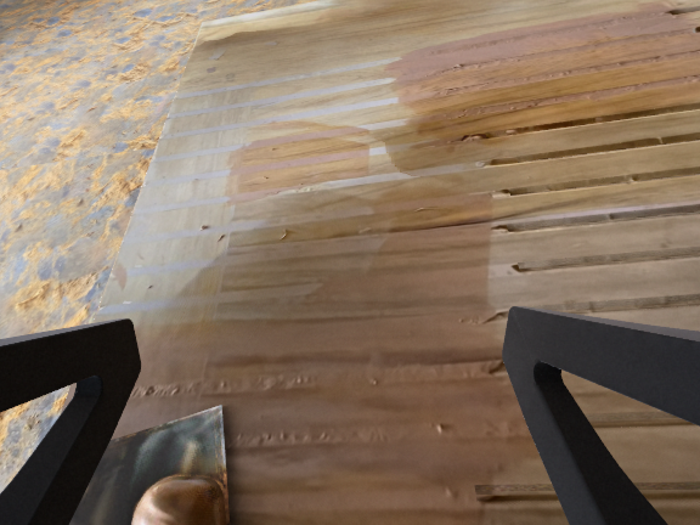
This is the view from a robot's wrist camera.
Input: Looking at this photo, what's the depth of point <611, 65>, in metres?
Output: ~0.329 m
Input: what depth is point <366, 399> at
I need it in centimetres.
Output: ~21.7 cm
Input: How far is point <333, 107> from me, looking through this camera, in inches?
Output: ~13.9 in
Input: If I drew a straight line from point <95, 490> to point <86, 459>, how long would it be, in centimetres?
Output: ~18.3 cm
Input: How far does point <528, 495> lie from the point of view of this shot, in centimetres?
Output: ~18.6 cm
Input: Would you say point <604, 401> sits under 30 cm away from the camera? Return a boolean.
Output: true
